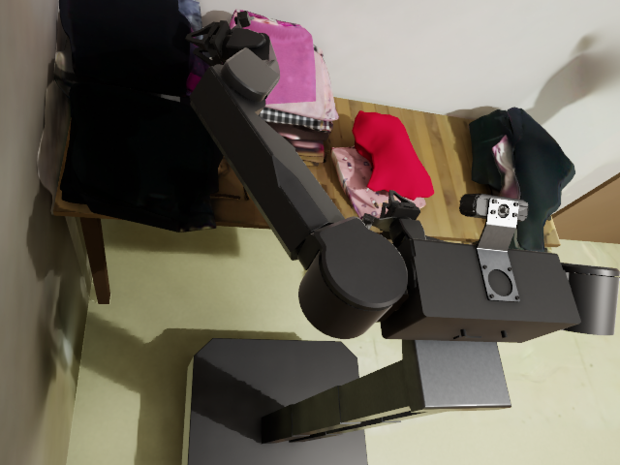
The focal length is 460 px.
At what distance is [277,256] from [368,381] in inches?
50.94

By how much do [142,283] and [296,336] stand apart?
667 millimetres

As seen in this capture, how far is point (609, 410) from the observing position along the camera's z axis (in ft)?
7.616

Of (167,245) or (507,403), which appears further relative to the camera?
(167,245)

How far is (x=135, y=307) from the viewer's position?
5.919 ft

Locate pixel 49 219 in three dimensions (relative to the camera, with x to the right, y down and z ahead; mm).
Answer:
(-589, -30, 1050)

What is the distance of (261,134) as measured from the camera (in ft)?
2.211

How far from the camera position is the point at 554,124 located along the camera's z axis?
177.3 centimetres

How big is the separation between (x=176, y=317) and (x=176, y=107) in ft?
3.414

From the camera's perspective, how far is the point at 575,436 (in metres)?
2.190

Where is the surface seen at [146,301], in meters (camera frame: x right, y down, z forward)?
(-0.644, 0.273, 1.828)

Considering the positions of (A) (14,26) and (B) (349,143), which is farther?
(B) (349,143)

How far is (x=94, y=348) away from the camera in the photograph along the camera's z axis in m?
1.695

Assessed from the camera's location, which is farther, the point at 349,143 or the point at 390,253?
the point at 349,143

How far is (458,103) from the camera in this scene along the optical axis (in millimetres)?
1616

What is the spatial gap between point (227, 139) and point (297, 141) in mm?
584

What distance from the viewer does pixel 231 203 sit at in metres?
1.202
